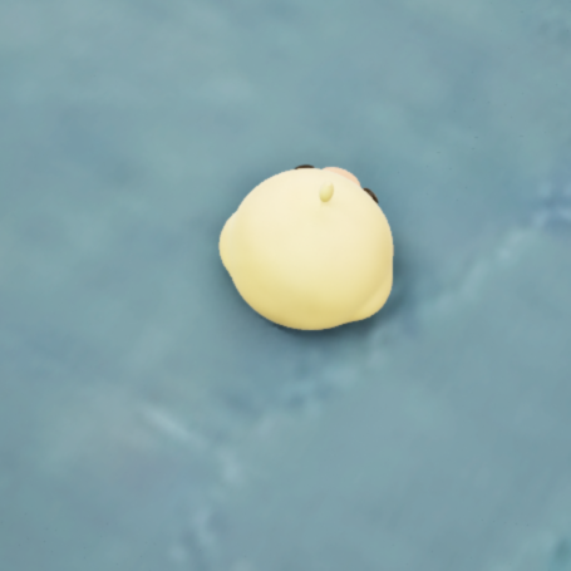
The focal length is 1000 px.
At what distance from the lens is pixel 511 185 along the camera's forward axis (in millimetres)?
230

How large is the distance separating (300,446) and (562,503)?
55 millimetres

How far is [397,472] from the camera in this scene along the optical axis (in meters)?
0.202

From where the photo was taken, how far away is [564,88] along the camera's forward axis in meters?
0.242

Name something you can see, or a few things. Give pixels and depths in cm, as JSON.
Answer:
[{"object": "small yellow toy", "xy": [282, 260], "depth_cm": 19.0}]

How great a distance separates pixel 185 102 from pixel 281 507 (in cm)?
9.5

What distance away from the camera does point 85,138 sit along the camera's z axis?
22.6 centimetres

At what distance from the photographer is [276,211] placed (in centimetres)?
19.1

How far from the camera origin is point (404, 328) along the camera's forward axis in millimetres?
214

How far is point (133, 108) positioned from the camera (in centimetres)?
23.0

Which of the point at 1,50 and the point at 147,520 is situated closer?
the point at 147,520

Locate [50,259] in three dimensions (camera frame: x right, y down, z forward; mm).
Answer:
(-49, -6, 214)

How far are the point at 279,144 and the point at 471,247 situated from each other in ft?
0.164

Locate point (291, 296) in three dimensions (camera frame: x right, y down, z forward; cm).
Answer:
(0.1, 0.2, 19.4)

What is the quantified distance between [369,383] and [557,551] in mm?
51

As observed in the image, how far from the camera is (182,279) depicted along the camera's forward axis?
21.5 centimetres

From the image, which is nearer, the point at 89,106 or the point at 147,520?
the point at 147,520
